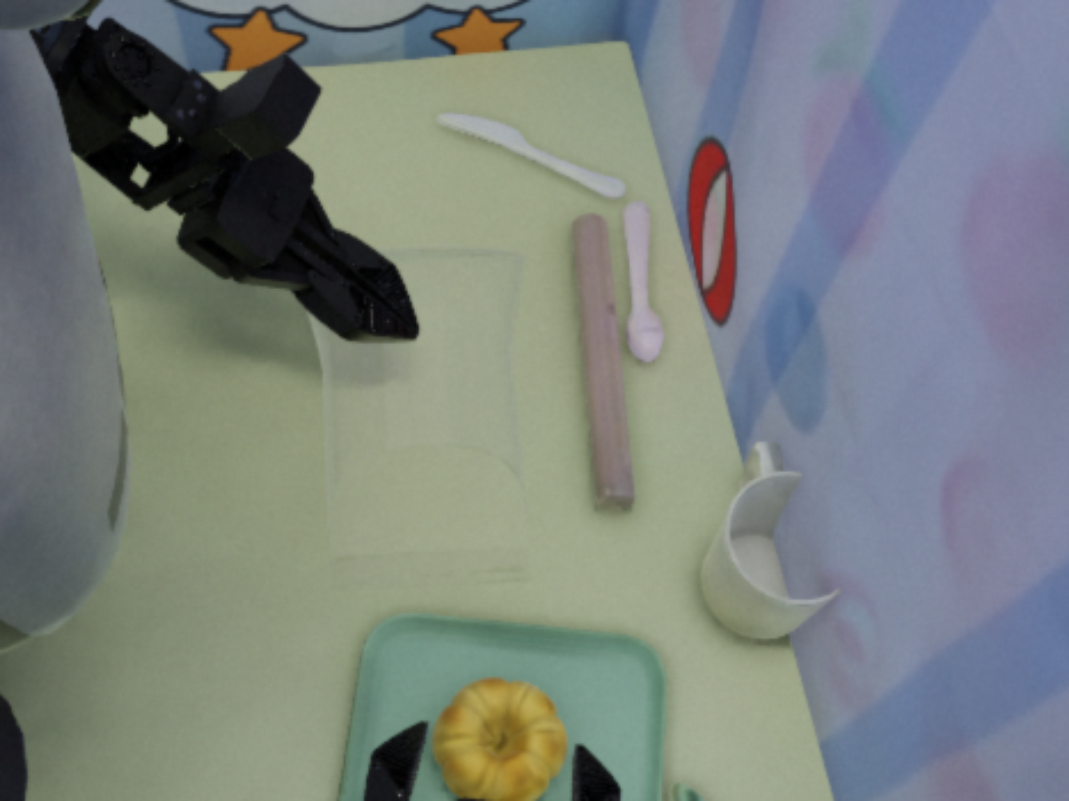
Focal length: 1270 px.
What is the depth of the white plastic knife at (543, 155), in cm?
109.6
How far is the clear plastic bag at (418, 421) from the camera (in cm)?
97.1
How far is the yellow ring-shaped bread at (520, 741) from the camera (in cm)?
85.6
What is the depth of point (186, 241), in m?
0.821
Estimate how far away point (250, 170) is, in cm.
81.1
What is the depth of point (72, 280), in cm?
44.1
